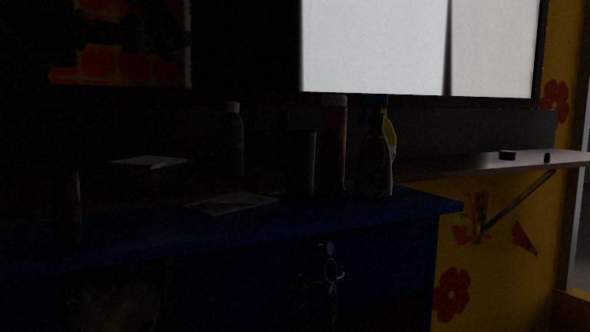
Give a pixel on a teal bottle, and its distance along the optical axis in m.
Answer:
(233, 147), 1.047 m

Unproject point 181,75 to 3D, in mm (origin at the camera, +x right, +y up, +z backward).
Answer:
(-270, 215, -1121)

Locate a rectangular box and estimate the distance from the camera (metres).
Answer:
[145, 173], 0.854 metres

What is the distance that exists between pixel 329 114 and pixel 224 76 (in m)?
0.386

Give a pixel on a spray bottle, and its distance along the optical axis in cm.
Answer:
(367, 165), 86.0 cm

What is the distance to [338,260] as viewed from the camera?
0.771 meters

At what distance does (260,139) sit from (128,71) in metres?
0.366

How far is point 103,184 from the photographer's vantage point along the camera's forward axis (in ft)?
3.119

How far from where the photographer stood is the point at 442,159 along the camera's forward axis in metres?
1.483

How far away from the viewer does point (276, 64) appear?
1244 millimetres

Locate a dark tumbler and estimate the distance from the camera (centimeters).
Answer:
(295, 187), 85.2 centimeters

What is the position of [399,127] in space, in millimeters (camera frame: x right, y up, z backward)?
(331, 123, -1489)

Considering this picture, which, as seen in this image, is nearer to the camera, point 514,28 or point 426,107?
point 426,107

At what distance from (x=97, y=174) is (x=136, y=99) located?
190 mm

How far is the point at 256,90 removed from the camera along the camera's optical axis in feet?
3.976

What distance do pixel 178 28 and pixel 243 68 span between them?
0.188 m

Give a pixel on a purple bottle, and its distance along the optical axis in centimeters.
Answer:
(62, 227), 55.5 centimeters

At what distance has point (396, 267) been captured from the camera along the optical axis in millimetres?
841

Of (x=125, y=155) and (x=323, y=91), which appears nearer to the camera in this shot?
(x=125, y=155)

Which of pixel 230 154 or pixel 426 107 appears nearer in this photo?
pixel 230 154

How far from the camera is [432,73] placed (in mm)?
1534

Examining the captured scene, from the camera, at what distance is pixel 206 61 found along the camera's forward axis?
114.7 centimetres
